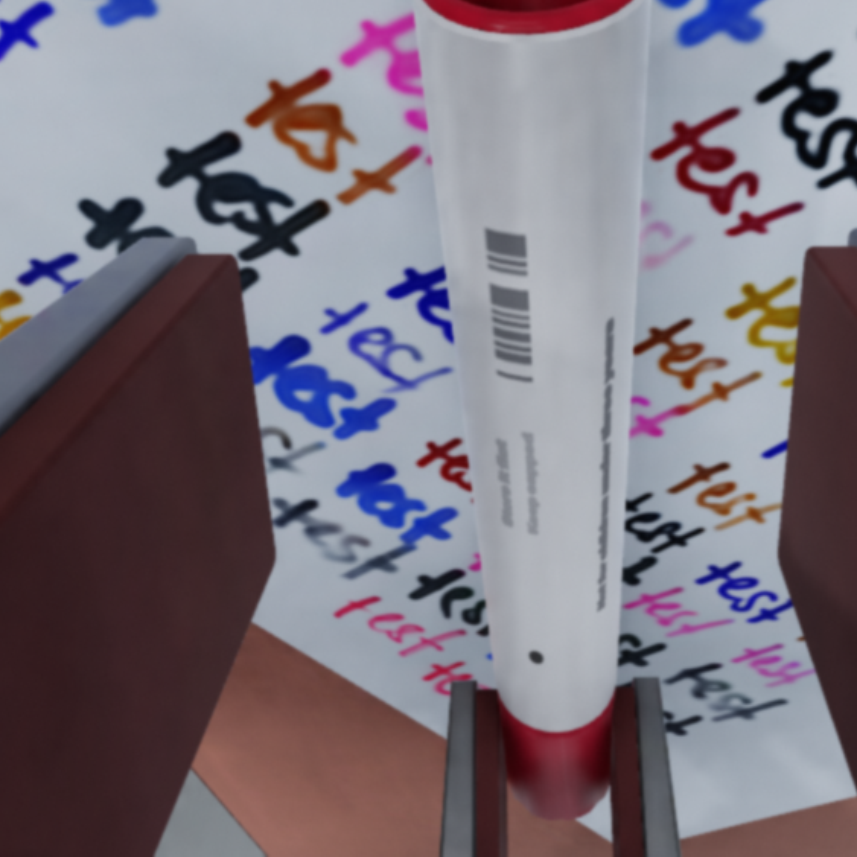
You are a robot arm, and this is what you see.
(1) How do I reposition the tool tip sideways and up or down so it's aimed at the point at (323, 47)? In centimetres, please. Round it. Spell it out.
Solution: Left: two centimetres, then up: two centimetres
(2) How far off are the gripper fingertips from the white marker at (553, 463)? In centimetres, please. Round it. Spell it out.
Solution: Three centimetres
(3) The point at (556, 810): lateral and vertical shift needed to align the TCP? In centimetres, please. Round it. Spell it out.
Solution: Right: zero centimetres, then down: nine centimetres
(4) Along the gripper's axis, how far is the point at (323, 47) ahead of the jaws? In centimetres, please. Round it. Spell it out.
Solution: Five centimetres
